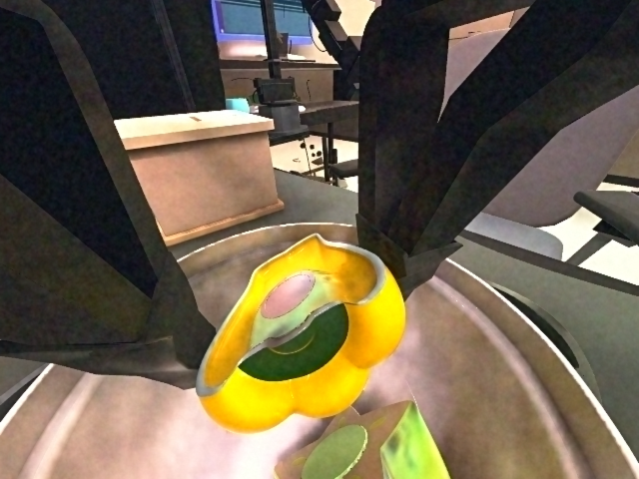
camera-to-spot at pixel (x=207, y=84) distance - 65.3 cm
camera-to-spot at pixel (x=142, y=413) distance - 7.0 cm
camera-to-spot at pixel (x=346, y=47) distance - 41.0 cm
